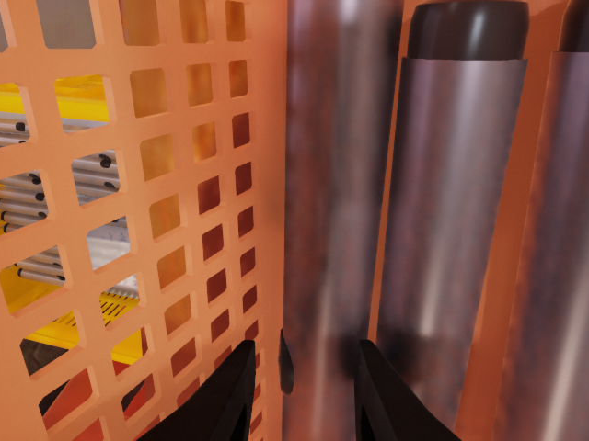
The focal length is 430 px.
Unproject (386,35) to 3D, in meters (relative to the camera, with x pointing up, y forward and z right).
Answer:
(0.034, 0.079, 0.017)

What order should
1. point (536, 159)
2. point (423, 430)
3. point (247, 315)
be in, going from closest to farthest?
point (423, 430) → point (536, 159) → point (247, 315)

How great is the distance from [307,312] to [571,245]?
56 millimetres

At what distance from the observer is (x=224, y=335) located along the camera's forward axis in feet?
0.329

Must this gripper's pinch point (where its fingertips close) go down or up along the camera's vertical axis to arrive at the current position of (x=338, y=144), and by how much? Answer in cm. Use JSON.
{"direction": "up", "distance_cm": 5.0}

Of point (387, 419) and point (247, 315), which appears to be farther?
point (247, 315)

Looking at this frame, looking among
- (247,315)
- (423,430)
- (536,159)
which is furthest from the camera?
(247,315)

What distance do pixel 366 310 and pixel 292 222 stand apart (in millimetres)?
30

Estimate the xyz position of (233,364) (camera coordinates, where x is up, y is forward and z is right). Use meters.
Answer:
(-0.031, 0.092, -0.013)

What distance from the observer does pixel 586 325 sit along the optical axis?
0.085m

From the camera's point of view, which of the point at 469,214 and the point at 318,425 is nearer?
the point at 469,214

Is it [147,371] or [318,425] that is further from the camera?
[318,425]

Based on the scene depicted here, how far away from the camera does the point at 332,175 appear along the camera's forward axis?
8.7 cm

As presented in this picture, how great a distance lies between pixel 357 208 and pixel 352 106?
21mm

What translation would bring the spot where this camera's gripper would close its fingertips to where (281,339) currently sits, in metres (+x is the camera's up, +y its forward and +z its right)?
(0.004, 0.004, -0.006)

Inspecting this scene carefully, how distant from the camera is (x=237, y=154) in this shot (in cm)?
9.0

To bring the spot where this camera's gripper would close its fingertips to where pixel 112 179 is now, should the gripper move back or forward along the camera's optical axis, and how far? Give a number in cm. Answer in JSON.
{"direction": "forward", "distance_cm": 57.1}

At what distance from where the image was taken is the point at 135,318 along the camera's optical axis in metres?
0.073

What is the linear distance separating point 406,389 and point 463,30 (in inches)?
2.50

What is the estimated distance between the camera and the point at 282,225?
0.374ft

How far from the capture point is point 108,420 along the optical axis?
0.072 metres

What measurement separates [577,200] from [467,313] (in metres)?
0.032

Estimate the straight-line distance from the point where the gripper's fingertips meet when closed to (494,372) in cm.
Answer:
5.6

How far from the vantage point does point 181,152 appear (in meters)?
0.075

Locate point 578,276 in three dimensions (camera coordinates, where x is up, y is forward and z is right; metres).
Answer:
(-0.011, 0.082, 0.054)

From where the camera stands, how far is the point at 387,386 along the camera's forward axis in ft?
0.263
